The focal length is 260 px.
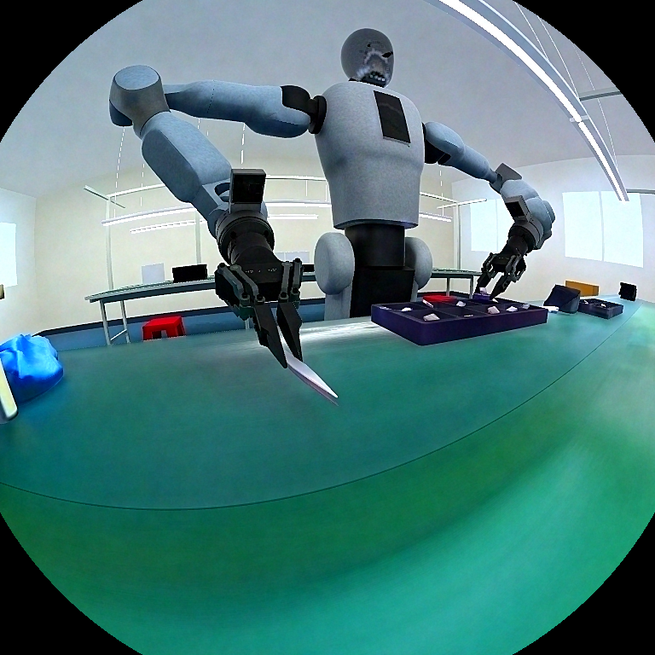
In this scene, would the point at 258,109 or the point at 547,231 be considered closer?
the point at 258,109

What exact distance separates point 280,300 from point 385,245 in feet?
1.27

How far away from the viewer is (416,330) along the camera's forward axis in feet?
0.99

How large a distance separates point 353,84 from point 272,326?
589 mm

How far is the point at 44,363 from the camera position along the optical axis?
6.30 inches

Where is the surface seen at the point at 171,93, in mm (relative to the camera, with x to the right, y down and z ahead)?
(-295, -444, 282)

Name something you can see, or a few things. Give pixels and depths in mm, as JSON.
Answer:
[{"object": "dark purple compartment tray", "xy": [492, 324], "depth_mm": 332}, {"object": "silver tweezers", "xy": [304, 372], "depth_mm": 163}, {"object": "black pouch", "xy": [572, 295], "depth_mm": 463}]

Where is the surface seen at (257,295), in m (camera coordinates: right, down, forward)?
(-0.059, -0.027, 0.213)

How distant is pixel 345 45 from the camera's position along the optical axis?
1.300 ft

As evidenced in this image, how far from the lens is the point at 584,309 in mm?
484

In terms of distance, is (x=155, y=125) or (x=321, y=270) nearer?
(x=155, y=125)

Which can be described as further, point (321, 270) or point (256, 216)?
point (321, 270)

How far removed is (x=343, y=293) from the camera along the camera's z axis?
21.76 inches

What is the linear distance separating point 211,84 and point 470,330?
0.62 m

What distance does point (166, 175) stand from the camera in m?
0.30

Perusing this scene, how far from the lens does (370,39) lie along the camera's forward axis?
0.35 meters

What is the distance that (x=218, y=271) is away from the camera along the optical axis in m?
0.23

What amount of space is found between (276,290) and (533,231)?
0.56 metres
